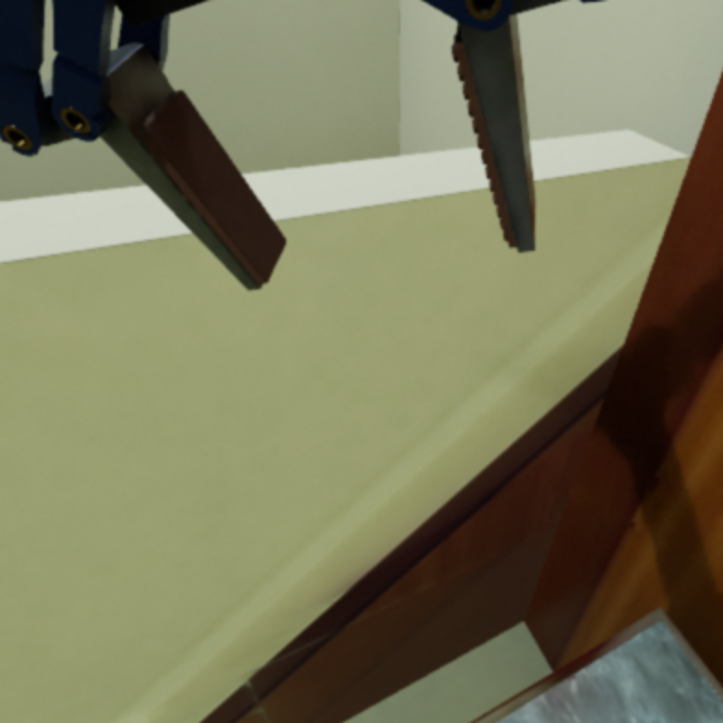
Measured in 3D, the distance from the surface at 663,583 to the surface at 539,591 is 20.5 inches.
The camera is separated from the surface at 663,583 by 32.2 inches.
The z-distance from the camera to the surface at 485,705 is 51.9 inches.
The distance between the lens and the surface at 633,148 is 22.1 inches.
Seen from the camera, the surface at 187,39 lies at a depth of 43.5 inches.
